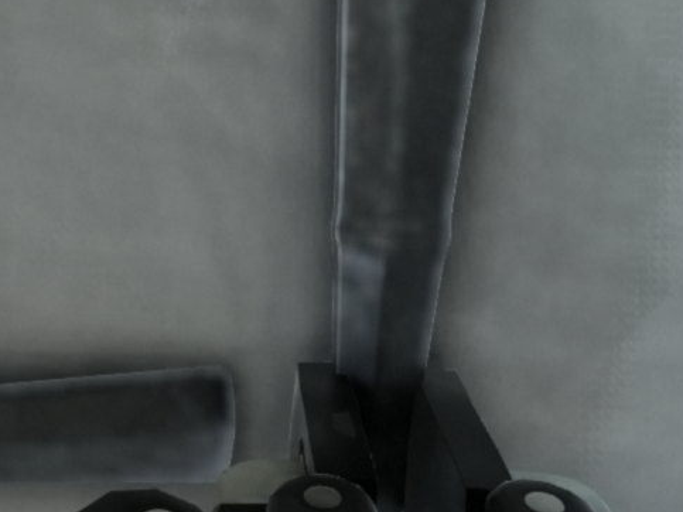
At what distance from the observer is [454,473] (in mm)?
142

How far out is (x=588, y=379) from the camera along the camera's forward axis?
0.184 metres

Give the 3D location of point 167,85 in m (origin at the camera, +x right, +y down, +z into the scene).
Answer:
(-0.025, -0.025, 0.162)

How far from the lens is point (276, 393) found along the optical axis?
0.588 feet

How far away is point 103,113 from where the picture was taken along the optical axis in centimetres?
16.2

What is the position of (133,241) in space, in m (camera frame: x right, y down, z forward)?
(-0.032, -0.002, 0.169)

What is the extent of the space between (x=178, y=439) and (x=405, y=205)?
5.3 cm

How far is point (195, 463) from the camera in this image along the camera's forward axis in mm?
179

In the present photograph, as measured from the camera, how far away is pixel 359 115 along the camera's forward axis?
15.3 centimetres

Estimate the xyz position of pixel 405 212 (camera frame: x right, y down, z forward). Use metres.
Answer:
(0.009, -0.006, 0.157)

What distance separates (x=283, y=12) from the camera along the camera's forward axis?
6.30 inches

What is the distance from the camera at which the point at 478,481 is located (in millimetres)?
138

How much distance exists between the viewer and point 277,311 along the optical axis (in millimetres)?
175
